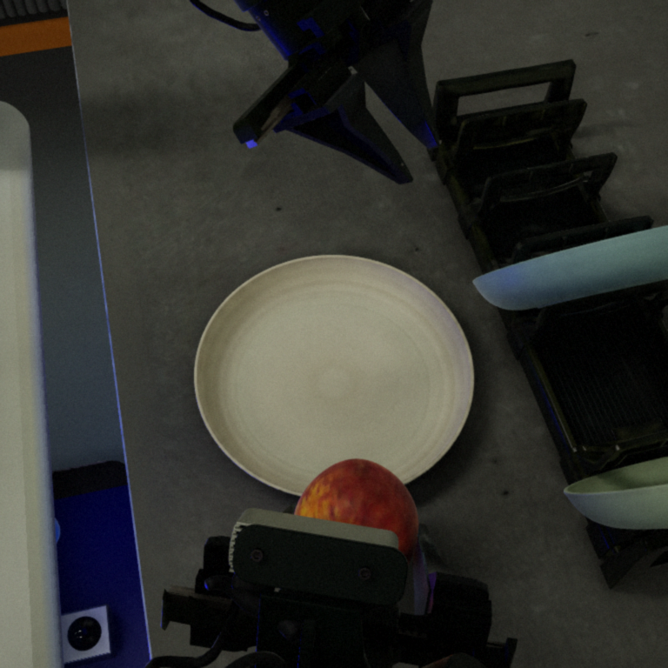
Of the black plate rack at x=502, y=211 and the green plate at x=631, y=494, the one sitting further away is the black plate rack.
Of the blue plate at x=562, y=279 and the white plate at x=299, y=394, the one sitting further away is the white plate.
Of the surface at x=11, y=525 and the surface at x=417, y=23, the one sitting further away is the surface at x=11, y=525.
Of the surface at x=62, y=325 and the surface at x=490, y=49, the one sitting further away is the surface at x=62, y=325.
Of the surface at x=185, y=531 and the surface at x=367, y=105, the one sitting further away is the surface at x=367, y=105.
The image puts the surface at x=344, y=423 at a depth of 610mm.
